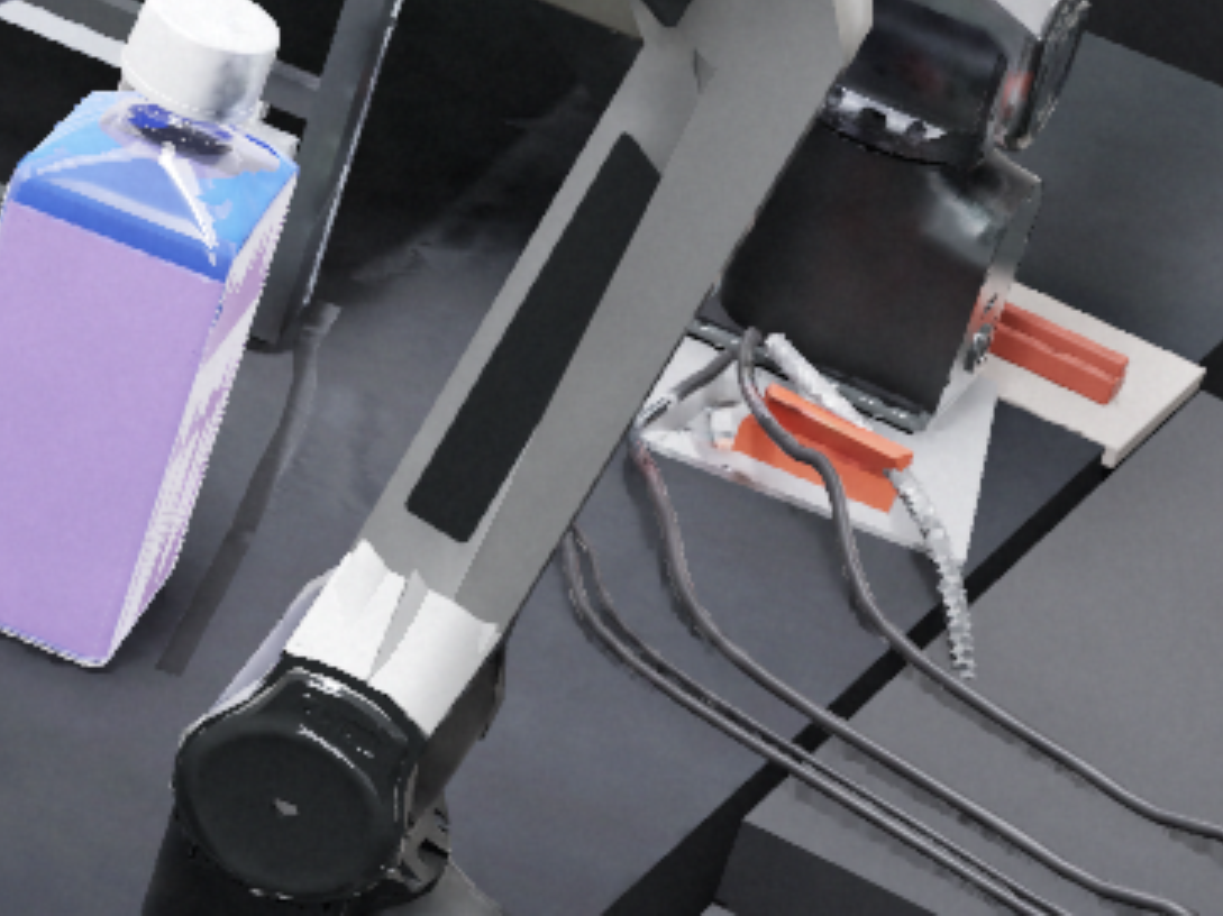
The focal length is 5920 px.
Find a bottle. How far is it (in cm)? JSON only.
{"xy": [112, 207], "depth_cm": 164.8}
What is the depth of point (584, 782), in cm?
172.7
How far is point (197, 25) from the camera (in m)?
1.648
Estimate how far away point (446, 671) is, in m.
1.459
